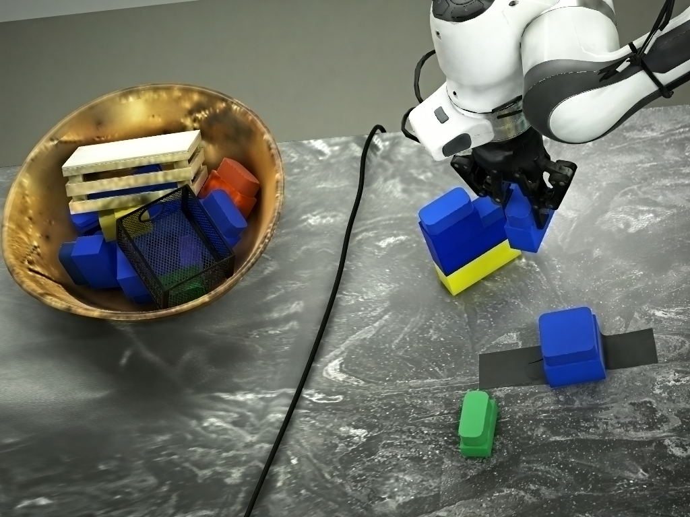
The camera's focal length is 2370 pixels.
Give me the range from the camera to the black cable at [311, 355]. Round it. 9 feet.
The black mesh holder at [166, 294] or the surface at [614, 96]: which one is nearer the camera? The surface at [614, 96].
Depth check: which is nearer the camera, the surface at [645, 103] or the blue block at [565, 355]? The surface at [645, 103].
